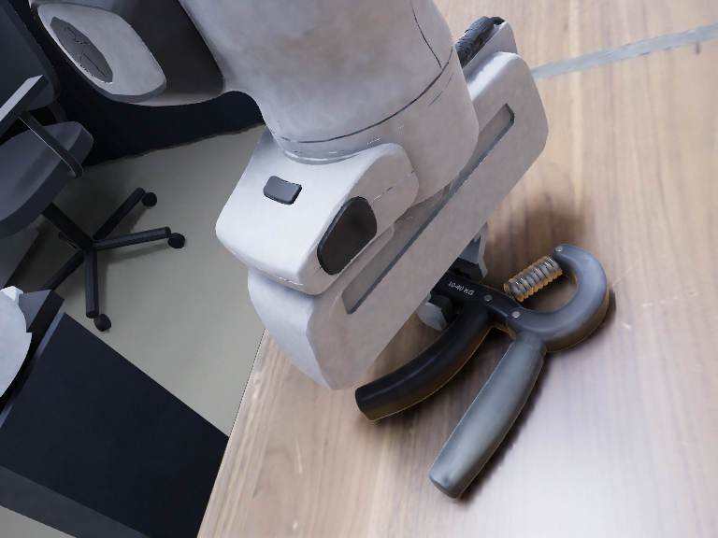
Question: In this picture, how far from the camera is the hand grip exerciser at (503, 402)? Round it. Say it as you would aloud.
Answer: thirty-one centimetres

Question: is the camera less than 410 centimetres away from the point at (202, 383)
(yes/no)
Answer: yes

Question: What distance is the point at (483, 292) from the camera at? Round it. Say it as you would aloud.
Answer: thirty-six centimetres

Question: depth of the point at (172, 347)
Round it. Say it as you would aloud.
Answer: one hundred eighty-three centimetres

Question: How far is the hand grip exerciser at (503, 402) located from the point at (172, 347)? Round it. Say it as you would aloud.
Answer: one hundred sixty-six centimetres

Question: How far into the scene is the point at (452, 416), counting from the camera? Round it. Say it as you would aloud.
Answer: thirty-four centimetres

